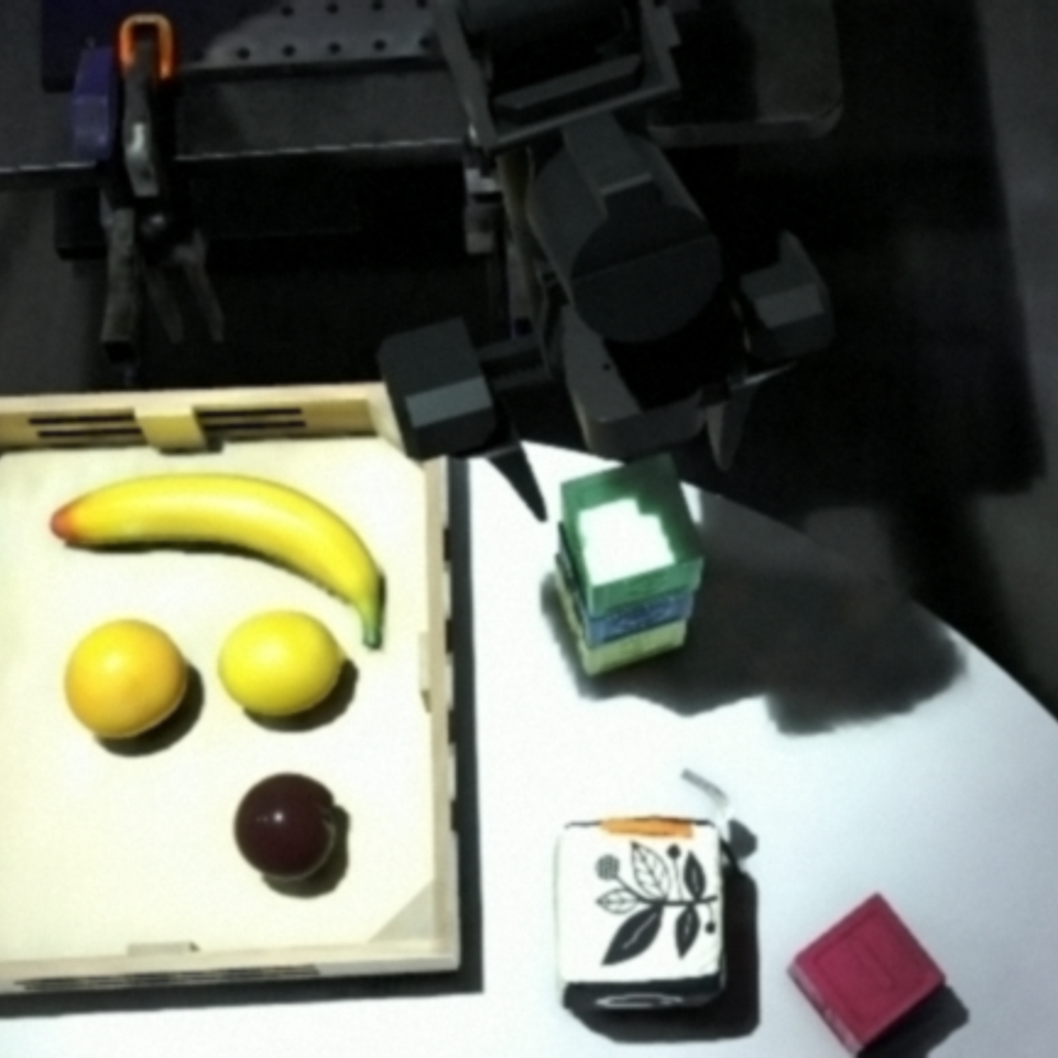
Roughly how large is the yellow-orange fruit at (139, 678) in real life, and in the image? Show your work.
True size ≈ 5.9 cm
Edges: (63, 678), (185, 678)
Apparent size = 185 − 63 = 122 px
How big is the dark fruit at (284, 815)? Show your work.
True size ≈ 5.2 cm
Edges: (284, 772), (284, 879)
Apparent size = 879 − 772 = 107 px
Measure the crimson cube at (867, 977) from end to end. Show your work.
True size ≈ 5.3 cm
Edges: (828, 928), (898, 1016)
Apparent size = √((898 − 828)² + (1016 − 928)²) = 112 px
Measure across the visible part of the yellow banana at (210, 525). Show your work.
True size ≈ 15.2 cm
Edges: (102, 487), (379, 584)
Apparent size = √((379 − 102)² + (584 − 487)²) = 293 px
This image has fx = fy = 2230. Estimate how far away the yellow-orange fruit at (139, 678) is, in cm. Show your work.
Depth = focal length × true size ÷ apparent size = 2230 × 5.9 ÷ 122 = 107.8 cm
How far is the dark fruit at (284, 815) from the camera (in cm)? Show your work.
Depth = focal length × true size ÷ apparent size = 2230 × 5.2 ÷ 107 = 108.4 cm
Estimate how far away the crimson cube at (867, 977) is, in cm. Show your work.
Depth = focal length × true size ÷ apparent size = 2230 × 5.3 ÷ 112 = 105.5 cm
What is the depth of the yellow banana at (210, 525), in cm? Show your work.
Depth = focal length × true size ÷ apparent size = 2230 × 15.2 ÷ 293 = 115.7 cm
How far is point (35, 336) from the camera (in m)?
1.972
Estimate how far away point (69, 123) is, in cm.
122.5
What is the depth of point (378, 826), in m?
1.128
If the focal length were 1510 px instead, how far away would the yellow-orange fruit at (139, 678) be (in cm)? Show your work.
Depth = focal length × true size ÷ apparent size = 1510 × 5.9 ÷ 122 = 73.0 cm
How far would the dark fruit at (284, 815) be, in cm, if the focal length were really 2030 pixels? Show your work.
Depth = focal length × true size ÷ apparent size = 2030 × 5.2 ÷ 107 = 98.7 cm
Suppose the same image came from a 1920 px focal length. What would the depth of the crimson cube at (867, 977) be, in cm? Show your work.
Depth = focal length × true size ÷ apparent size = 1920 × 5.3 ÷ 112 = 90.9 cm
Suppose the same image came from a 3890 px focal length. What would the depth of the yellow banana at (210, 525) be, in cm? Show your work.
Depth = focal length × true size ÷ apparent size = 3890 × 15.2 ÷ 293 = 201.8 cm
